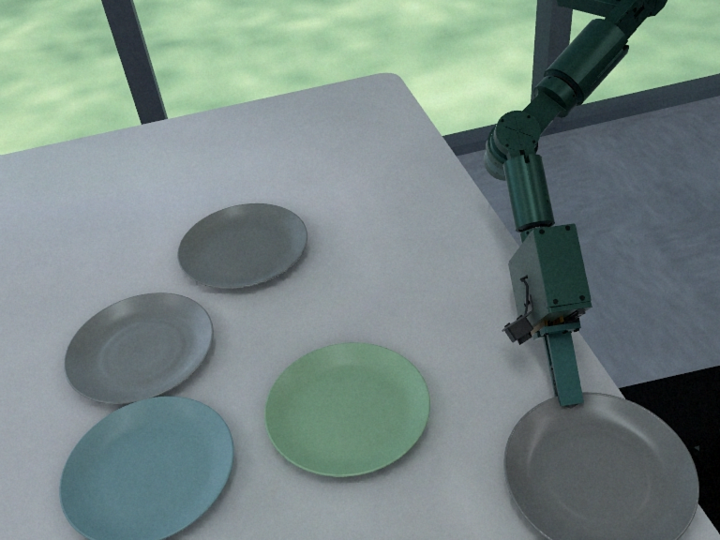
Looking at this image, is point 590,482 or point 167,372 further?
point 167,372

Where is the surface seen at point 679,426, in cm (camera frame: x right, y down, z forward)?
(52.1, 25.5, 124.7)

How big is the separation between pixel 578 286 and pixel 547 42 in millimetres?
1795

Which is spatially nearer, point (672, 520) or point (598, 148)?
point (672, 520)

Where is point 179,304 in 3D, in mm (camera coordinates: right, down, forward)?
(-234, 44, 993)

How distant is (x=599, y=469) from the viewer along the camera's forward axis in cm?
76.0

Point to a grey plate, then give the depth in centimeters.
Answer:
(637, 487), 74.3 centimeters

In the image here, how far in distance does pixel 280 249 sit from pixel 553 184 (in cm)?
152.7

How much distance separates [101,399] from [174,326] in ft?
0.45

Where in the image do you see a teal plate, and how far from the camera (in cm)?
[152, 442], 84.0 cm

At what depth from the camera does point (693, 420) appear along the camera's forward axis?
1.25m

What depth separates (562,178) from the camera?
241.2 centimetres

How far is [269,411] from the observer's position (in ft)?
2.77

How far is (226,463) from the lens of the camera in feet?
2.62

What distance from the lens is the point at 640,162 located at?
2437 mm

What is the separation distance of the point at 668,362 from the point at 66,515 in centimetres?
148.2

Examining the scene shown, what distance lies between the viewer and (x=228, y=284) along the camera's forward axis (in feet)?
3.33

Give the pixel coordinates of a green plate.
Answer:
(332, 398)

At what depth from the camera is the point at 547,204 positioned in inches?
33.08

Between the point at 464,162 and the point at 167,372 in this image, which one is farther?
the point at 464,162
